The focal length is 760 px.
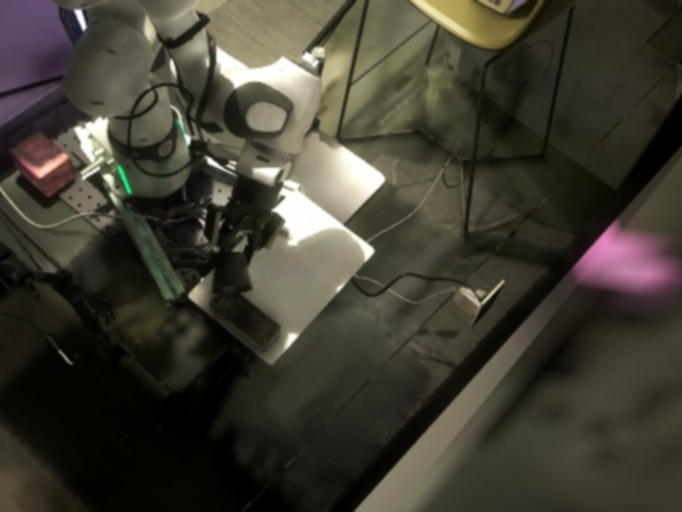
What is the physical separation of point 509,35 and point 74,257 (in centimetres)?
106.2

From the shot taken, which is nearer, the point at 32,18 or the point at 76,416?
the point at 32,18

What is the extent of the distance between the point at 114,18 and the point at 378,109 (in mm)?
1542

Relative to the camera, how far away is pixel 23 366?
2107mm

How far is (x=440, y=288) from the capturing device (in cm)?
228.8

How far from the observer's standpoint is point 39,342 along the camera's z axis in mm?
2143

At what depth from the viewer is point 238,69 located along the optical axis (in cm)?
111.2

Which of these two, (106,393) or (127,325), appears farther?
(106,393)

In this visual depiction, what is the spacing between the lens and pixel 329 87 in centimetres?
263.1

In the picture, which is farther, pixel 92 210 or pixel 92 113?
pixel 92 210

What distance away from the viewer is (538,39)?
229.7cm

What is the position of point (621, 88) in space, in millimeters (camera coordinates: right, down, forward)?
(807, -481, 2197)

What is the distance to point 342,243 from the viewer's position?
143.3cm

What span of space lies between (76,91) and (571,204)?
5.776 ft

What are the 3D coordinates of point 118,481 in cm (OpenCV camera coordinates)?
(-57.8, 58.7, 197.5)

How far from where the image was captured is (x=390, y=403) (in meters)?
2.112

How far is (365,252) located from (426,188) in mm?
1071

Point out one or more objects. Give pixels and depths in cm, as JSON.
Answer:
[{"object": "red box", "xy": [31, 158], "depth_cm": 143.8}, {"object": "seat", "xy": [463, 23], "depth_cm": 180.8}, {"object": "dark cup", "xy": [234, 265], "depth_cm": 125.4}, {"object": "dark grey block", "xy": [250, 330], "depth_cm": 130.8}]
